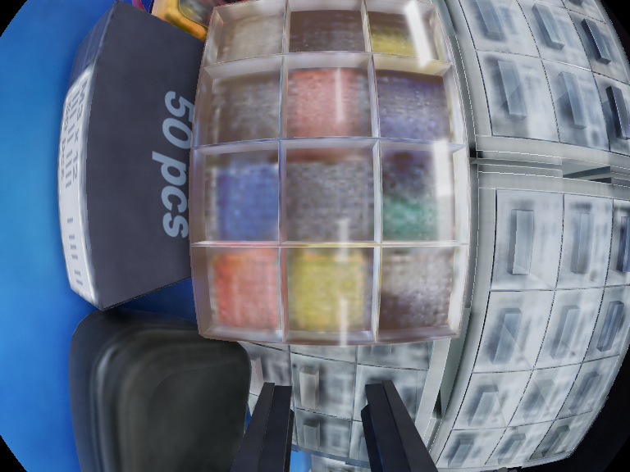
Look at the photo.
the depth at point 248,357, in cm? ~14.0 centimetres
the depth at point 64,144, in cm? ~7.5 centimetres
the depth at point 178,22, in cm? ~10.1 centimetres
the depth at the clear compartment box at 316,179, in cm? ~10.7 centimetres
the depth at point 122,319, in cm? ~9.5 centimetres
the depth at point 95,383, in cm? ~6.4 centimetres
